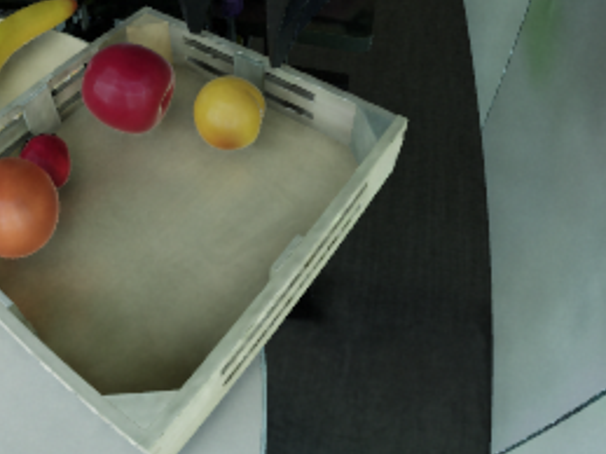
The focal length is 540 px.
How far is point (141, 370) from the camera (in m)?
0.33
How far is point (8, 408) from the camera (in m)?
0.31
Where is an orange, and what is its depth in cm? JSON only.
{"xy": [19, 225], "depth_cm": 34.0}
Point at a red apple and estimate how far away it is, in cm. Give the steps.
Location: (129, 78)
Edge pixels: (107, 125), (147, 46)
Span in pixels = sqrt((147 - 107)^2 + (125 - 46)^2) = 89 px
True span ≈ 7.3 cm
Distance from the camera = focal length * true span / span in pixels = 540 * 7.3 / 89 = 44.3 cm
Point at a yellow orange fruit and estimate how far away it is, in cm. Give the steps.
Location: (216, 113)
Edge pixels: (229, 75), (229, 149)
Span in pixels = 149 - 75 = 74 px
True span ≈ 5.9 cm
Distance from the camera = focal length * true span / span in pixels = 540 * 5.9 / 74 = 43.1 cm
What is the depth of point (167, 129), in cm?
47.4
